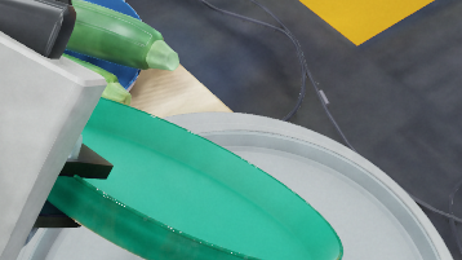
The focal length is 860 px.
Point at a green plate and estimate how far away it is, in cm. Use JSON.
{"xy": [182, 211], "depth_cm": 44.2}
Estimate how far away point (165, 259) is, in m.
0.359
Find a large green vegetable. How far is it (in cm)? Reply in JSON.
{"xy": [109, 35], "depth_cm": 72.2}
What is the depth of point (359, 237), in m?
0.673
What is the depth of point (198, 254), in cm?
35.8
